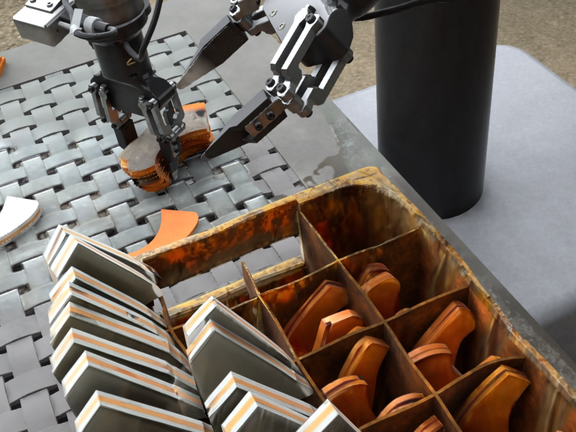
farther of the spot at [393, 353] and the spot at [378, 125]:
The spot at [378, 125]
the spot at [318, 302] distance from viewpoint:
62.2 centimetres
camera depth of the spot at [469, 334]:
62.4 centimetres
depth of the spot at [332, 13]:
48.6 centimetres
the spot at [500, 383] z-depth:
54.0 centimetres
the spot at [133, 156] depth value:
85.8 centimetres
